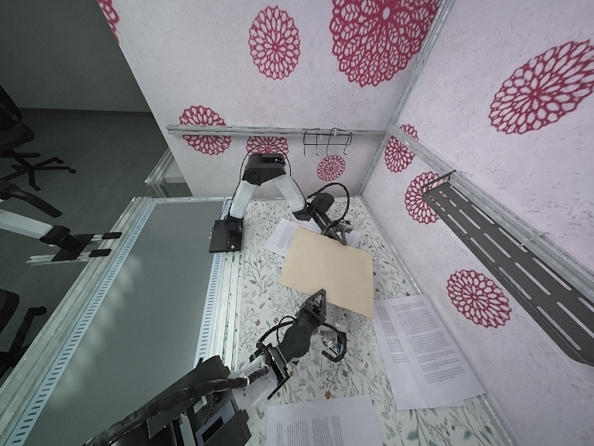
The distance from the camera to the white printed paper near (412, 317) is 647 millimetres.
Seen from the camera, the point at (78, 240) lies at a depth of 724 millimetres.
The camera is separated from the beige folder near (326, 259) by 602 millimetres.
